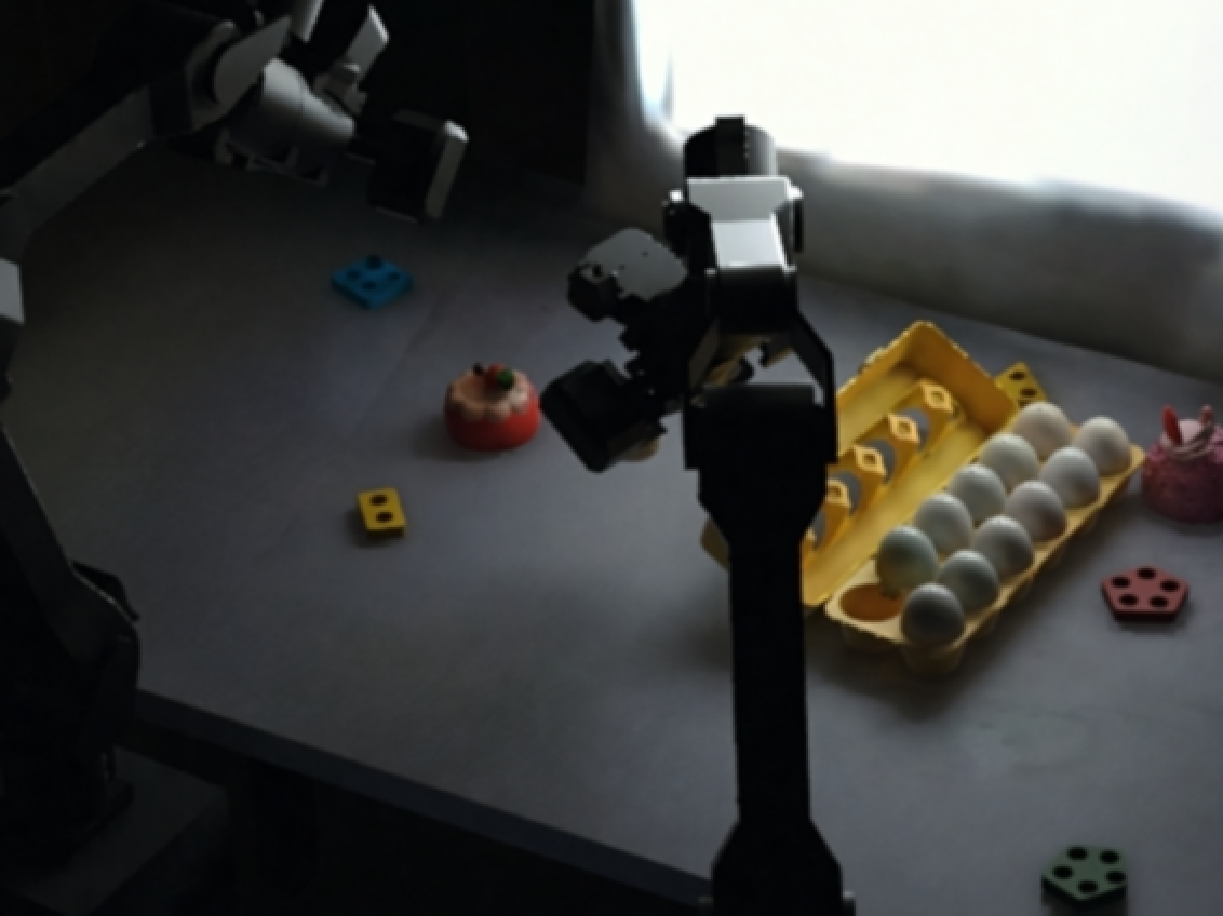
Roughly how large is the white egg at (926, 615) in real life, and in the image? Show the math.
True size ≈ 3.8 cm
Endpoints: (901, 615), (963, 615)
Apparent size = 963 - 901 = 62 px
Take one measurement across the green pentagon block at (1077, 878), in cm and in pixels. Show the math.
True size ≈ 5.1 cm
Endpoints: (1041, 878), (1127, 878)
Apparent size = 1127 - 1041 = 86 px
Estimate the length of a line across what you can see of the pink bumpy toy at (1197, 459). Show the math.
True size ≈ 7.0 cm
Endpoints: (1197, 419), (1197, 524)
Apparent size = 524 - 419 = 105 px
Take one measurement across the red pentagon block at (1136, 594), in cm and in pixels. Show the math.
True size ≈ 5.4 cm
Endpoints: (1101, 594), (1187, 594)
Apparent size = 1187 - 1101 = 86 px
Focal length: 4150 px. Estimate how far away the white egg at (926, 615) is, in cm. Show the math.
Depth = focal length × true size / apparent size = 4150 × 3.8 / 62 = 254.4 cm
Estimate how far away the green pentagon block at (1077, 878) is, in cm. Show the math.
Depth = focal length × true size / apparent size = 4150 × 5.1 / 86 = 246.1 cm
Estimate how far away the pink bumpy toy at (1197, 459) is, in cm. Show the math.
Depth = focal length × true size / apparent size = 4150 × 7.0 / 105 = 276.7 cm
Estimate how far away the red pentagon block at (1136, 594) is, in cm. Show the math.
Depth = focal length × true size / apparent size = 4150 × 5.4 / 86 = 260.6 cm
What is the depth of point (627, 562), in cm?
268.8
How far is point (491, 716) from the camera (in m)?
2.556
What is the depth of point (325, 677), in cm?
259.2
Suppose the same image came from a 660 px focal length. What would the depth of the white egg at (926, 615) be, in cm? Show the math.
Depth = focal length × true size / apparent size = 660 × 3.8 / 62 = 40.5 cm
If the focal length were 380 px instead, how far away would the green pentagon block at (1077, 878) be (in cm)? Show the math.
Depth = focal length × true size / apparent size = 380 × 5.1 / 86 = 22.5 cm
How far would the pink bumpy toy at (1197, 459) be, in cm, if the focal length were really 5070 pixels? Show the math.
Depth = focal length × true size / apparent size = 5070 × 7.0 / 105 = 338.0 cm
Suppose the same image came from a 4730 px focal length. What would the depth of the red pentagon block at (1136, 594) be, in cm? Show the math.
Depth = focal length × true size / apparent size = 4730 × 5.4 / 86 = 297.0 cm
